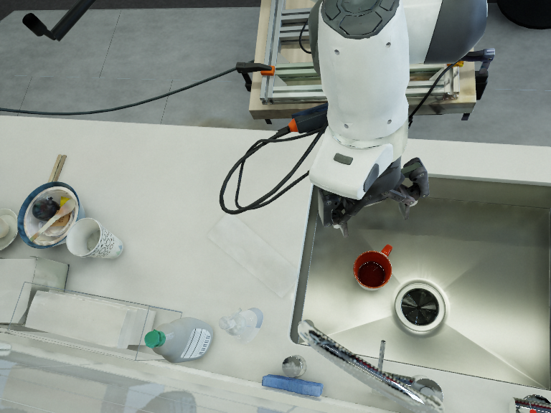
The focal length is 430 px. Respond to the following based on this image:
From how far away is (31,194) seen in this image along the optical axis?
1.125 metres

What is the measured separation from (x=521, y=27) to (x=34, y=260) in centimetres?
215.8

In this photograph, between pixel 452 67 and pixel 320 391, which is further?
pixel 452 67

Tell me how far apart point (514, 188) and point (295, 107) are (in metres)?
0.600

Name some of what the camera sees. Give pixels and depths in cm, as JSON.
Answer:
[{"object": "dish soap bottle", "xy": [189, 334], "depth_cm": 85.0}, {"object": "flat whitish rectangle", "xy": [242, 251], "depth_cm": 101.9}, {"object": "tall faucet", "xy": [365, 372], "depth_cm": 53.6}, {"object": "paper cup", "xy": [78, 239], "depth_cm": 102.1}]

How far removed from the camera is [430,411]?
54.8 centimetres

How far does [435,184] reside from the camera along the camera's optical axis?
1041 mm

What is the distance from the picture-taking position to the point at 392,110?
43.4 centimetres

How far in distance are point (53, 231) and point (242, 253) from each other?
19.94 inches

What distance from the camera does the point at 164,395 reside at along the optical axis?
67.2cm

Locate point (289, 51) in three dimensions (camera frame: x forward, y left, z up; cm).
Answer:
(130.3, -4.2, 46.6)

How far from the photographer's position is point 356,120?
1.442ft

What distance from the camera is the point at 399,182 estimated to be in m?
0.568

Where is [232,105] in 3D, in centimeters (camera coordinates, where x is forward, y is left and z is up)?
(218.6, 21.5, 50.7)

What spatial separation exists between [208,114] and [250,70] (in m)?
0.993

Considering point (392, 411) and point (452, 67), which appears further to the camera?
point (452, 67)

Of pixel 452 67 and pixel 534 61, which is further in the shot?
pixel 534 61

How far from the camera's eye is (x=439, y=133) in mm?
1908
